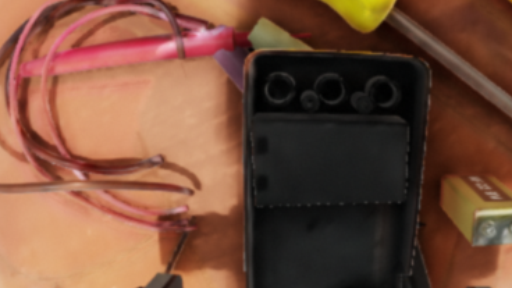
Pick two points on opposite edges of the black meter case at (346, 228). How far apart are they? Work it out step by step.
True span ≈ 6.9 cm
Endpoints: (243, 224), (417, 231)
Apparent span = √((417 − 243)² + (231 − 224)²) = 174 px
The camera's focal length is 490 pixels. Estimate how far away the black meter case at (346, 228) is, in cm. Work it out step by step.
Depth = focal length × true span / apparent span = 490 × 6.9 / 174 = 19.4 cm
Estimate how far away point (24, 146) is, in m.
0.195
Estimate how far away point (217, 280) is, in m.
0.229
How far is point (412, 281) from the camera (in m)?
0.220
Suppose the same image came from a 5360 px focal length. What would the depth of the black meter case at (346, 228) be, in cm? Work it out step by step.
Depth = focal length × true span / apparent span = 5360 × 6.9 / 174 = 212.6 cm
